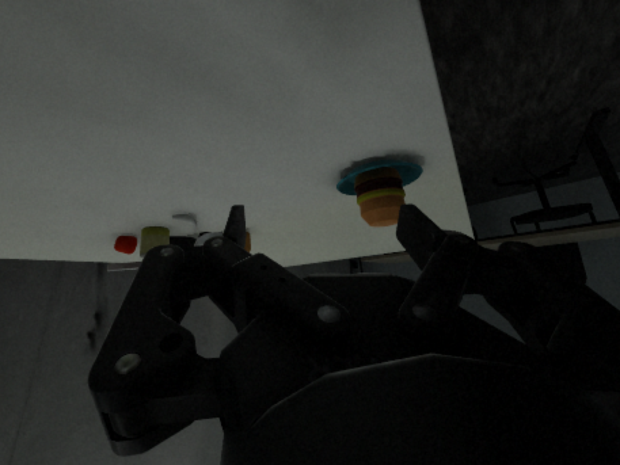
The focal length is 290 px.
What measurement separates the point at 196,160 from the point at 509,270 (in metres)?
0.246

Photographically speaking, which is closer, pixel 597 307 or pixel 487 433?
pixel 487 433

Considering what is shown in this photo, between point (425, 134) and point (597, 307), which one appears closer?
point (597, 307)

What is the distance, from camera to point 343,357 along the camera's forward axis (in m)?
0.079

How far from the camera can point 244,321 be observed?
0.106 metres

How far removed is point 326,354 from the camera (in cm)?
7.9

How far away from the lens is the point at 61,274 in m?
1.266

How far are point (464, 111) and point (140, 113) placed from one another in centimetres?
200.3

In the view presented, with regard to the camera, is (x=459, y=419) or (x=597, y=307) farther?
(x=597, y=307)

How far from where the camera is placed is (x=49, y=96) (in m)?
0.155

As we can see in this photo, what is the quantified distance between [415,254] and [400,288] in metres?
0.056

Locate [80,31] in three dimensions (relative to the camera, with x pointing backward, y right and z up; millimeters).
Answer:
(-118, -110, 96)

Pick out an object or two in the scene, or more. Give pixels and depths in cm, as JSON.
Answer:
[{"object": "blue dish", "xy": [409, 175], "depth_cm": 35.6}]

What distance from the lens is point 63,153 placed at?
0.723ft

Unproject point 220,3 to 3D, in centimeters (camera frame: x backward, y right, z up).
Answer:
(-11.7, -4.1, 10.4)

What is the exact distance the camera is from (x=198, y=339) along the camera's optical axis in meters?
1.859

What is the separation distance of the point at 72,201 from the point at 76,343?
1.362 m

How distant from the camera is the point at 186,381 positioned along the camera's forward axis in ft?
0.249
